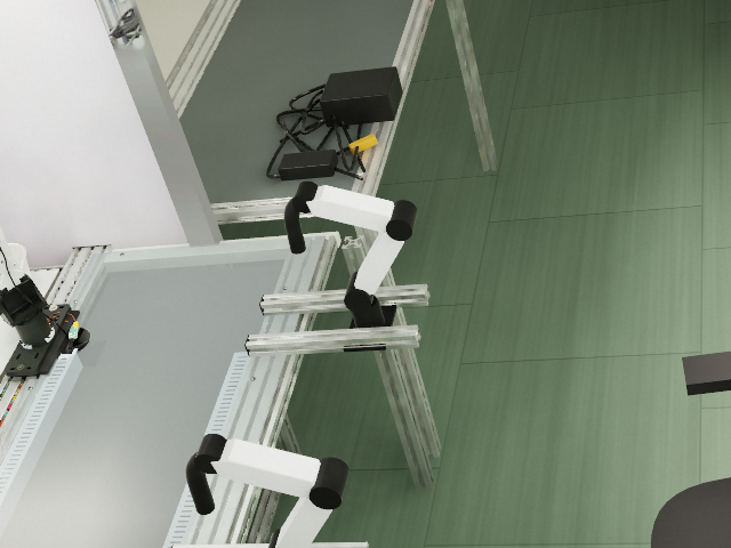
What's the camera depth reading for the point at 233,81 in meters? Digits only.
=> 3.47
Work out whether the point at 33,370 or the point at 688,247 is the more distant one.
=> point at 688,247
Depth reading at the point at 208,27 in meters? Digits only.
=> 3.73
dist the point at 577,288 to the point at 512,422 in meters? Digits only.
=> 0.51
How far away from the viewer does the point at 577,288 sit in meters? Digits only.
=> 3.74
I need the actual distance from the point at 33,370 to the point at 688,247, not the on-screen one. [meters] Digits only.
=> 1.85
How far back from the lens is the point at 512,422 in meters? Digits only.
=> 3.40
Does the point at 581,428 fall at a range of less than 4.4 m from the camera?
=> Yes
